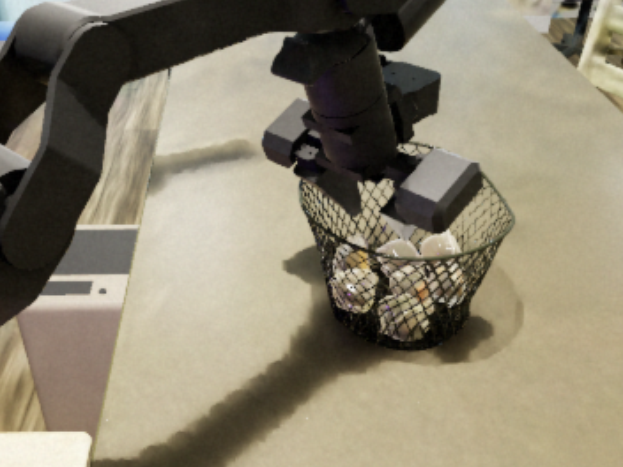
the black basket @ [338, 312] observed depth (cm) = 65.1
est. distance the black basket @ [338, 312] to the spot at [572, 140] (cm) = 49.5
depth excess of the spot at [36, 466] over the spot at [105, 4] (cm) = 28.9
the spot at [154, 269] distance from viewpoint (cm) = 71.5
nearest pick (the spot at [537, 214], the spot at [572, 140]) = spot at [537, 214]
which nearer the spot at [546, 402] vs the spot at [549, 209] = spot at [546, 402]
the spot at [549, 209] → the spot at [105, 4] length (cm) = 59.9
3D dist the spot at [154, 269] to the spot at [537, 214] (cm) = 41.8
